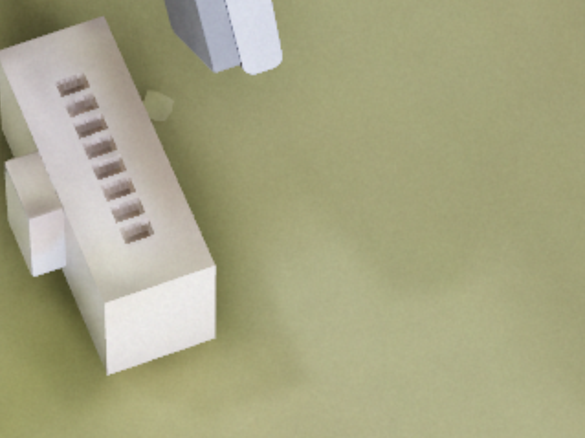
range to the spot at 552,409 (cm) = 50.6
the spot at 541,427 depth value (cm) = 50.5
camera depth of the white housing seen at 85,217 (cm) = 49.7
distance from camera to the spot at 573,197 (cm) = 51.9
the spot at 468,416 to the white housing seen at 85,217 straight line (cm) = 4.7
